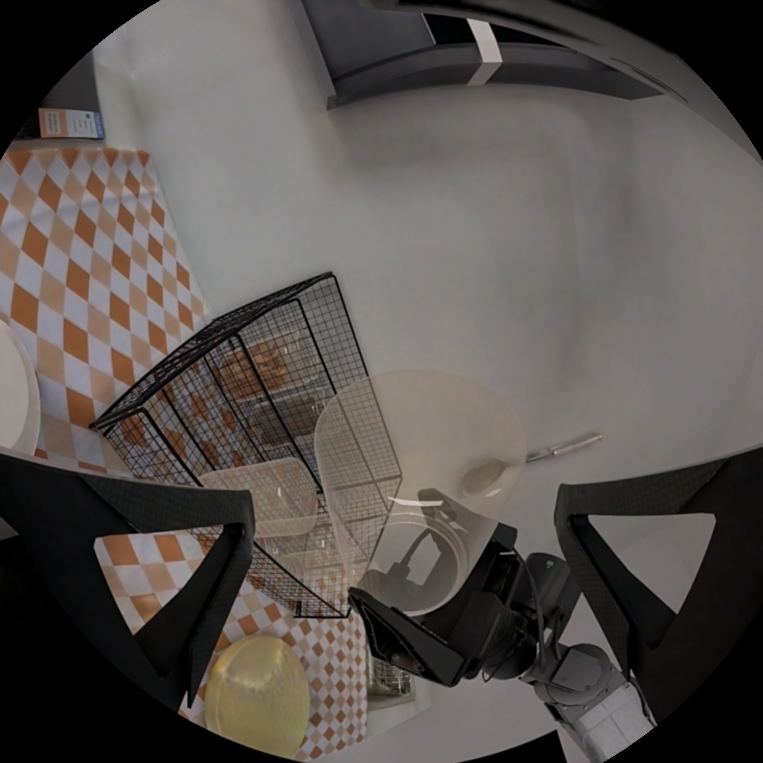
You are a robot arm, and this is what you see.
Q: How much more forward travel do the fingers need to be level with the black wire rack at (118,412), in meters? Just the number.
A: 0.094
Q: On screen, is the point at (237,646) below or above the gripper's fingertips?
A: below
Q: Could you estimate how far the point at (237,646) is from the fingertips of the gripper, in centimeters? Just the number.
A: 36.7
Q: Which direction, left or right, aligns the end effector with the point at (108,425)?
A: left
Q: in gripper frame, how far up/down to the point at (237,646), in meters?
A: down by 0.283
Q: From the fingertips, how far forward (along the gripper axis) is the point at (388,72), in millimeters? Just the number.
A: 152
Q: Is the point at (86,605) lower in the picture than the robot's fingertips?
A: yes
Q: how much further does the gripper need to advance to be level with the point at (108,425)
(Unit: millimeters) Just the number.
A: 101
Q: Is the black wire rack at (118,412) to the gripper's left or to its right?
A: left
